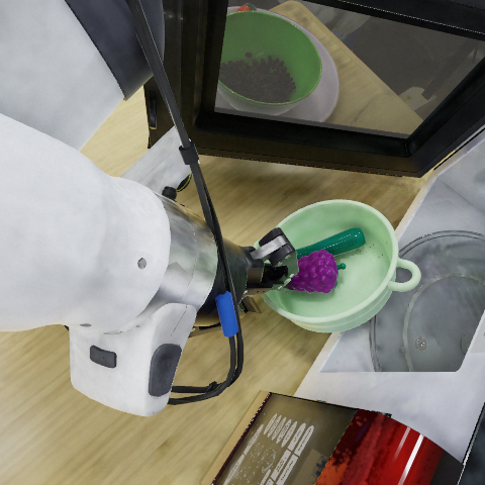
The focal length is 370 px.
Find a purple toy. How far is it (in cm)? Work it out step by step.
Position in the image: (321, 272)
Edges: (307, 292), (327, 252)
Span in pixels = √((327 − 307)² + (292 − 252)²) = 45 px
Actual span ≈ 5.0 cm
Depth = focal length × actual span / span in pixels = 370 × 5.0 / 45 = 41.1 cm
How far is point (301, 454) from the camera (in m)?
0.198
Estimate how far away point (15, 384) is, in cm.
36.0
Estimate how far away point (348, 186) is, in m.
0.530
